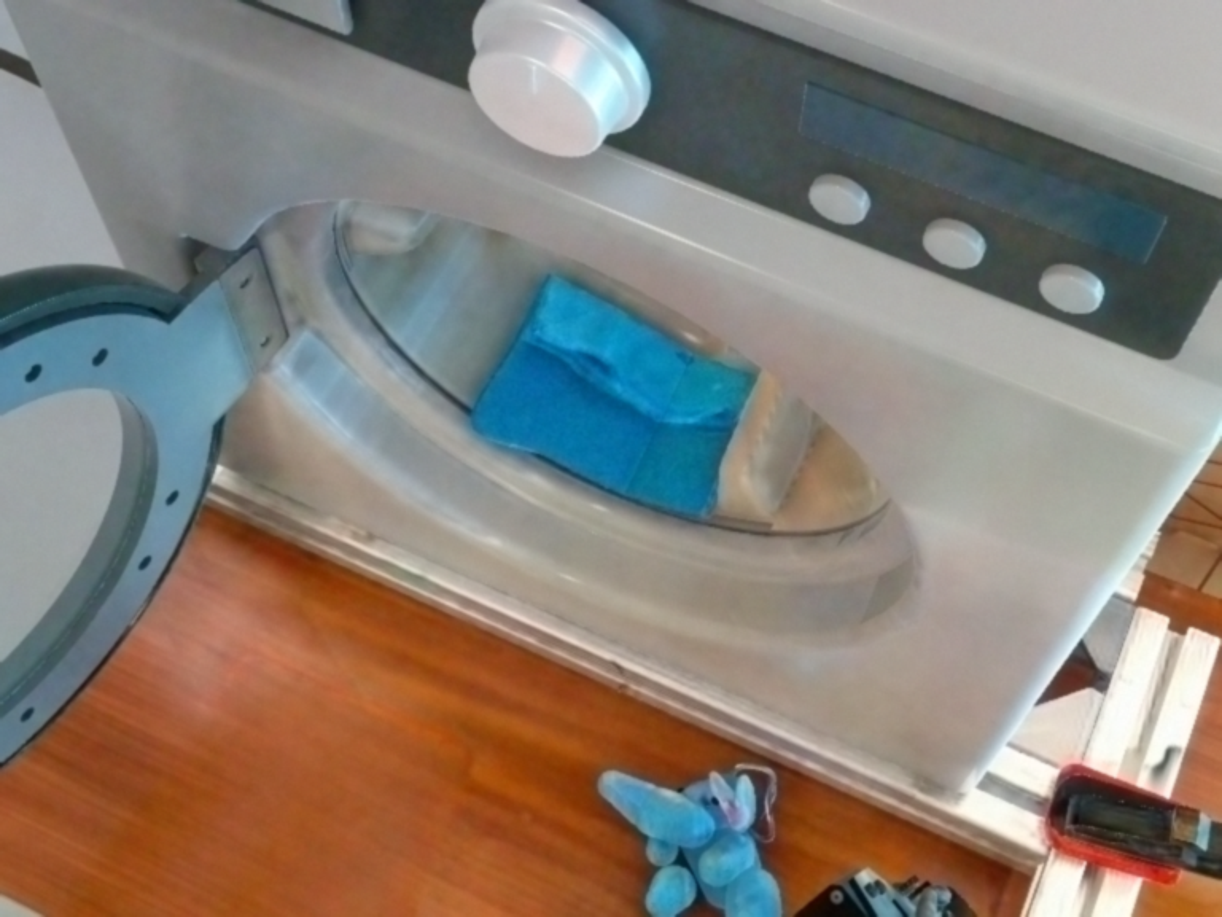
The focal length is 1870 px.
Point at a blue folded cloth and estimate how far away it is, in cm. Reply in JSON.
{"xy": [584, 416], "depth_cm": 79.7}
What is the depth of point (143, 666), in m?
0.873
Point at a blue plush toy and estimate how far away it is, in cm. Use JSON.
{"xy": [726, 858], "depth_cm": 78.5}
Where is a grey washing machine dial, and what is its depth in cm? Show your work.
Pixel: (543, 72)
Edge pixels: (467, 78), (648, 78)
Apparent size = 648 - 467 = 181 px
Physical size ≈ 4.7 cm
Depth = focal length * physical size / apparent size = 1870 * 4.7 / 181 = 48.6 cm
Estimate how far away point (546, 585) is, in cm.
80.9
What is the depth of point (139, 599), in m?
0.758
